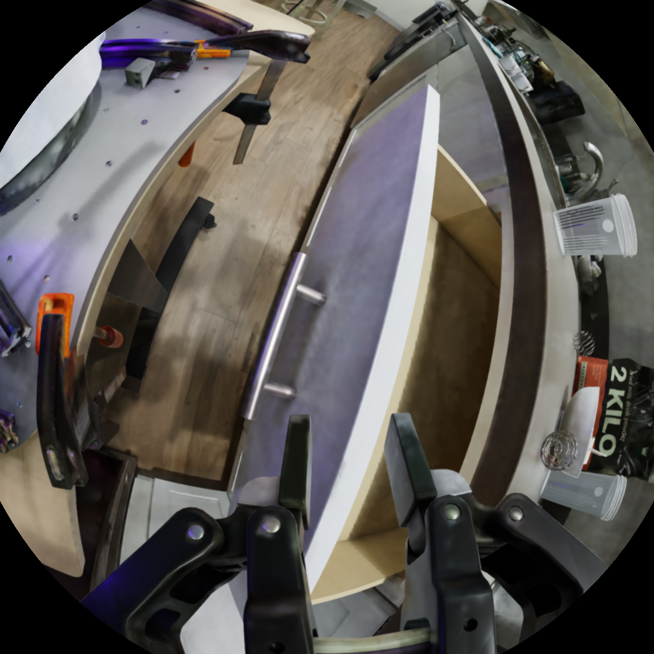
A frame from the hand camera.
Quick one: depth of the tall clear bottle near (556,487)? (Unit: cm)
27.7 cm.
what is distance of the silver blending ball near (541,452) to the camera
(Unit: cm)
20.6 cm.
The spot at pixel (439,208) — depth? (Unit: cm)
32.5 cm.
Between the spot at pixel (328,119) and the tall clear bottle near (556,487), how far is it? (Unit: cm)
177.4 cm.
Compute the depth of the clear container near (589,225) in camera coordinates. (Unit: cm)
19.5 cm.
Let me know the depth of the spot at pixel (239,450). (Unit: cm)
77.8 cm.
